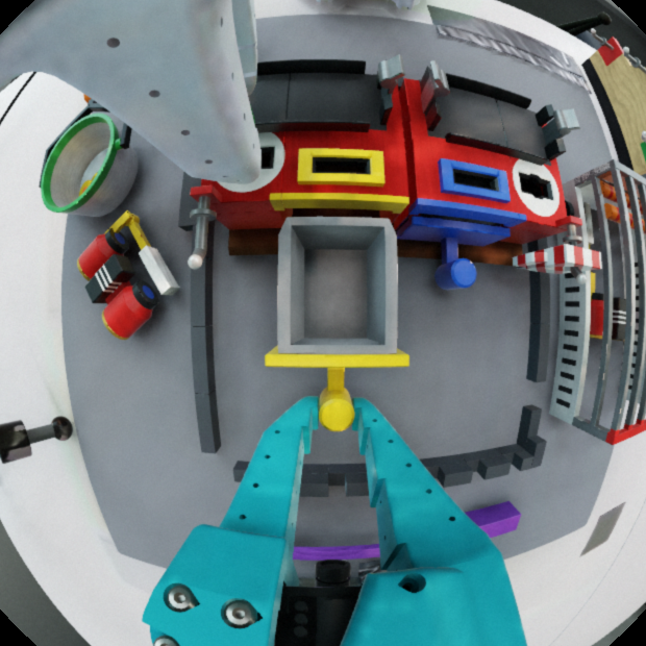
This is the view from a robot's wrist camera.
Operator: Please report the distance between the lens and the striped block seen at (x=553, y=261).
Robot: 9 centimeters
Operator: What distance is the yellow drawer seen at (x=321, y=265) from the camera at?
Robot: 11 centimeters
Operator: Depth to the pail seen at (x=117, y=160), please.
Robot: 11 centimeters
